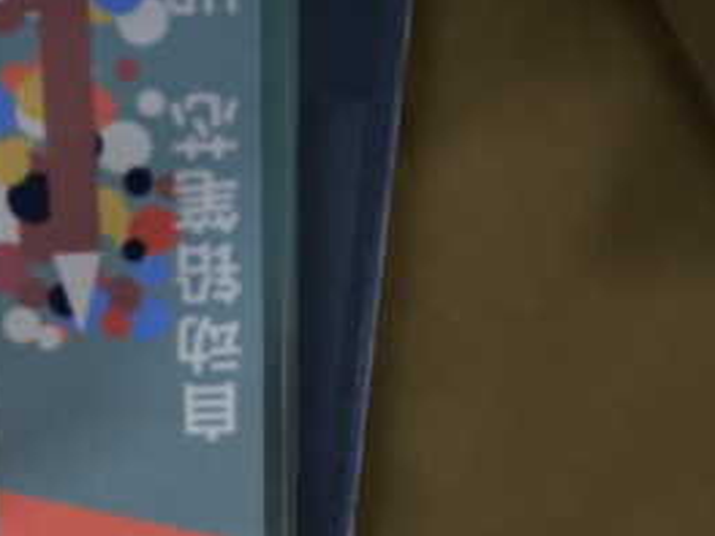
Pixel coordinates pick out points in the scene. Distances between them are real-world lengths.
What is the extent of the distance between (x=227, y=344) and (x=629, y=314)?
0.05m

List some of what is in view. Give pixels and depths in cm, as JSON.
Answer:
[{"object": "teal capped pack", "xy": [110, 518], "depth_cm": 10.5}]

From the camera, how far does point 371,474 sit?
0.428 ft

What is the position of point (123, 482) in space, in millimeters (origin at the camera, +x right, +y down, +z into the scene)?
(-21, 19, 104)

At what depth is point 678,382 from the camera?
134 millimetres

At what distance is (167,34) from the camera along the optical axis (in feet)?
0.31

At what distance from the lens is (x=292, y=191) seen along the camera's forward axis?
0.330ft

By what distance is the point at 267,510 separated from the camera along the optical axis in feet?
0.35

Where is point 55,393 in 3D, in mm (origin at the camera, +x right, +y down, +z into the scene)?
(-26, 11, 101)

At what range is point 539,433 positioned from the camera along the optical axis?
13.2cm

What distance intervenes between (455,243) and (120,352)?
0.04 meters

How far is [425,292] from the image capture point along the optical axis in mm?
126

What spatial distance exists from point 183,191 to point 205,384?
17 millimetres

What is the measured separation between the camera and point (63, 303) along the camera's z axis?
0.324ft
